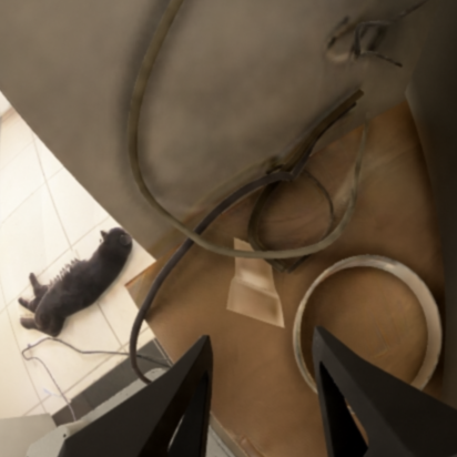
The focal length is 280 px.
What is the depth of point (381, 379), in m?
0.06
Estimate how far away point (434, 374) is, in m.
0.13
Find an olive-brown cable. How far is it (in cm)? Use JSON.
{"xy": [300, 151], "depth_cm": 16.7}
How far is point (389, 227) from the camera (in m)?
0.16
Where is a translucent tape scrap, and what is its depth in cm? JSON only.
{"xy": [254, 302], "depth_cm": 14.8}
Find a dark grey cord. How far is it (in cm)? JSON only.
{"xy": [221, 210], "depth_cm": 14.6}
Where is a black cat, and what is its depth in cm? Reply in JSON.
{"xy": [88, 286], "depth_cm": 84.2}
